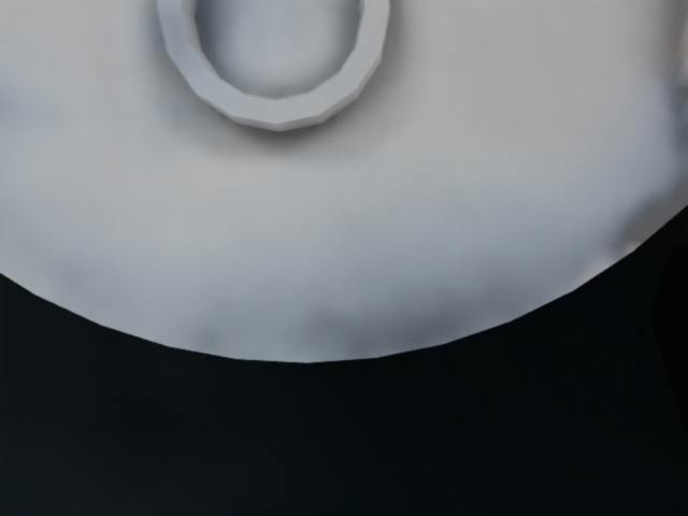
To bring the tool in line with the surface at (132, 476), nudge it left.
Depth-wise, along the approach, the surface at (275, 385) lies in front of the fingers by 1.1 inches.
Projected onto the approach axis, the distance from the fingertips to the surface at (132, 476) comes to 0.8 inches.
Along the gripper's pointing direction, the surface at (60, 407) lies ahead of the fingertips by 1.0 inches.
